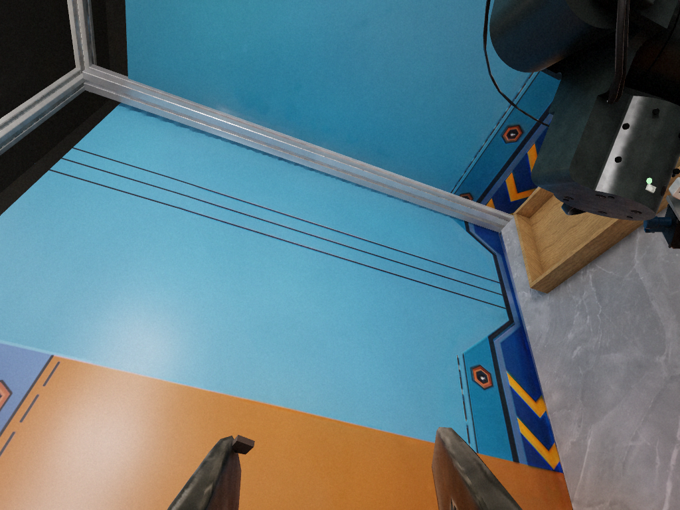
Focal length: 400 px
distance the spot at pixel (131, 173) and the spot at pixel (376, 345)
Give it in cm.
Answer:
55.7 centimetres
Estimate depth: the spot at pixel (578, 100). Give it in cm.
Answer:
24.2 centimetres
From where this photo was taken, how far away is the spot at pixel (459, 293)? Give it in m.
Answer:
0.842 metres
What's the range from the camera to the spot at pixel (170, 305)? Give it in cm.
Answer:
60.9 centimetres
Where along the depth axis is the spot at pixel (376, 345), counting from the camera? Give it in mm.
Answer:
683 millimetres
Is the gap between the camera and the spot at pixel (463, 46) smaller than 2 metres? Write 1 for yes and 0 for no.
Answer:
1
